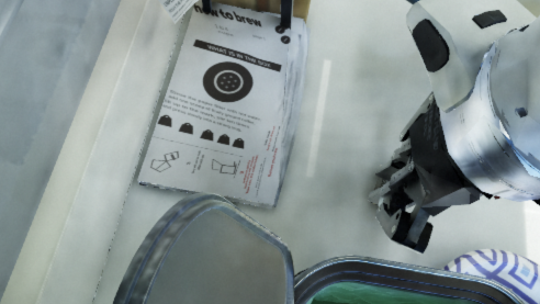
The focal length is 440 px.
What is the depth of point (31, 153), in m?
0.26
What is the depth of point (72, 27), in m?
0.28
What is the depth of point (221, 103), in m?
0.42
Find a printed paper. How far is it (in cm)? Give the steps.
Position in the image: (210, 97)
Edges: (167, 91), (299, 116)
Span in pixels = √((299 − 167)² + (116 − 91)²) = 134 px
Real span ≈ 12.9 cm
Distance = focal length × real span ÷ span in pixels = 440 × 12.9 ÷ 134 = 42.4 cm
